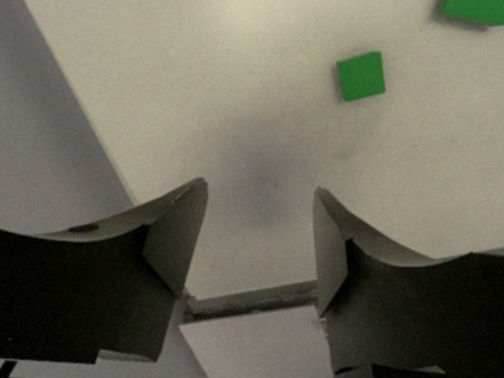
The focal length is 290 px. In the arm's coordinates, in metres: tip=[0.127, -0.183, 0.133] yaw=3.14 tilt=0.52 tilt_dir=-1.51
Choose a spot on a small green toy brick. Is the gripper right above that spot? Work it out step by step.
Small green toy brick: at (366, 80)
Going straight down, the gripper lands at: (273, 117)
Offset right in the image ≈ 0.073 m
Offset up in the image ≈ 0.040 m
Image right, in the arm's axes = (cos(yaw), sin(yaw)) = (cos(3.14), sin(3.14)) = (-1.000, 0.002)
Image up, in the arm's axes = (-sin(yaw), cos(yaw)) = (-0.002, -1.000)
Move = offset right · image right + offset up · image up = 0.073 · (-1.000, 0.002) + 0.040 · (-0.002, -1.000) = (-0.073, -0.040) m
Target = tip + move = (0.127, -0.183) + (-0.073, -0.040) = (0.054, -0.223) m
Distance to move = √((-0.073)² + (-0.040)²) = 0.083 m
Lined up (within 0.02 m)? 0.083 ≥ 0.02, so no
